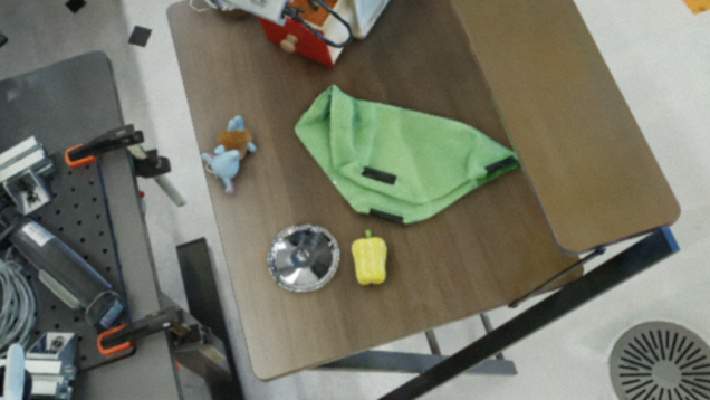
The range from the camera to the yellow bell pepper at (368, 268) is 987 millimeters.
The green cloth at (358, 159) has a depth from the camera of 1076 millimeters.
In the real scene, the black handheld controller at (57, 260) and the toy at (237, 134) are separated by 301 millimeters, point to point.
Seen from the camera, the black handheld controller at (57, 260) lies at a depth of 928 millimeters.
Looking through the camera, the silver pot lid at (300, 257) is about 1029 millimeters away.
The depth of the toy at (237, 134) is 1088 millimeters.
